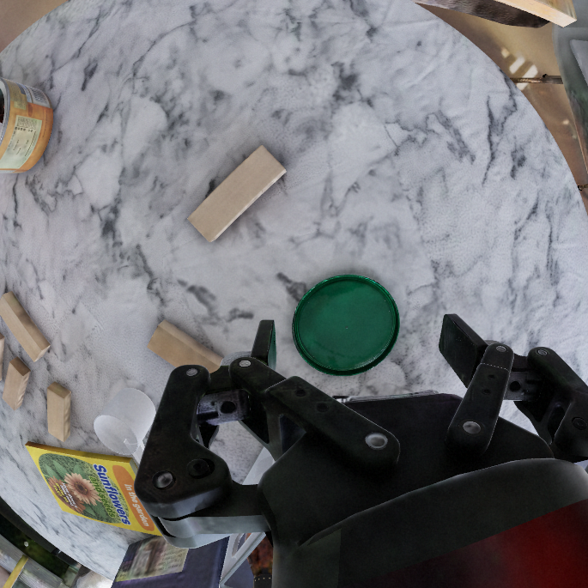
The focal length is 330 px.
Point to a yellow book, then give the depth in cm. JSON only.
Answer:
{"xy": [74, 473], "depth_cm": 31.6}

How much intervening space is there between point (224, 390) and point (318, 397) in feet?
0.124

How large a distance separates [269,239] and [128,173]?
129 millimetres

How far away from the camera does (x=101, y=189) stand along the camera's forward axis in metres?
0.233

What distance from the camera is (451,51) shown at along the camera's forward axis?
0.637 ft

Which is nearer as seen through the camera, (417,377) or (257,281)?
(257,281)

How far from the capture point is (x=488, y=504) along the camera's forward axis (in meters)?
0.032

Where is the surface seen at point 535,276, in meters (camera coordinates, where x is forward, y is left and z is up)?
(0.245, -0.221, 0.016)

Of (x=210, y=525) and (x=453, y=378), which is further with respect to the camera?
(x=453, y=378)

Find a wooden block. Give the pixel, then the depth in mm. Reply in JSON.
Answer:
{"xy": [15, 322], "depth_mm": 252}

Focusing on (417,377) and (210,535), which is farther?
(417,377)

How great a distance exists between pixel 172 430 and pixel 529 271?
0.988 ft

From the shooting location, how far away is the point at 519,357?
4.45 inches

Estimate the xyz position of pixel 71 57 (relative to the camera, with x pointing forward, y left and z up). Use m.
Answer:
(0.197, 0.207, 0.216)

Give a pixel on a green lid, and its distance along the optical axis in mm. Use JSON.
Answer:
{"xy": [335, 326], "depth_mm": 257}

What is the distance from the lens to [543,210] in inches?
8.96

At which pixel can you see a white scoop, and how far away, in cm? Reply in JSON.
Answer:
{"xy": [117, 422], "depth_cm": 27.7}

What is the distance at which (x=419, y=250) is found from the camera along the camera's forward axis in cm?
24.2

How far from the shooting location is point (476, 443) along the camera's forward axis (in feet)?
0.213

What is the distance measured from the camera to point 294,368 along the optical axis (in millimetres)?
272

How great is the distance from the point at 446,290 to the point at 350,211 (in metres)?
0.103
